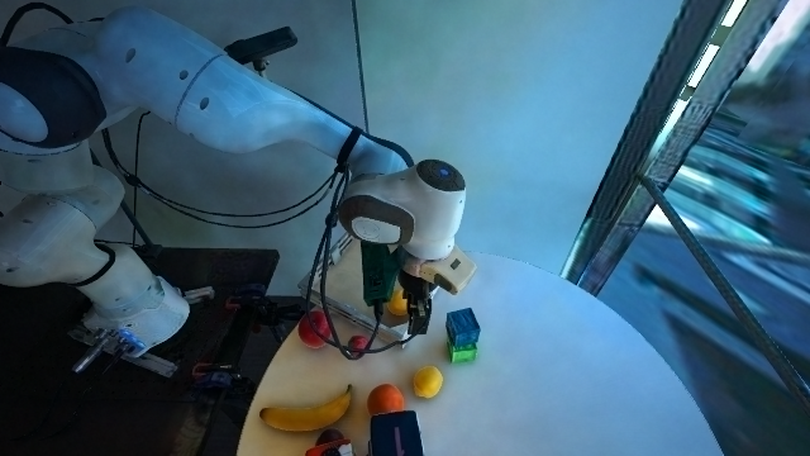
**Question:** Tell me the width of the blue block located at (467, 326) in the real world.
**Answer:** The estimated width of the blue block located at (467, 326) is 0.066 m.

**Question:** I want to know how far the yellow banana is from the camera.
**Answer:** From the viewpoint of this photo, the yellow banana is 0.679 m away.

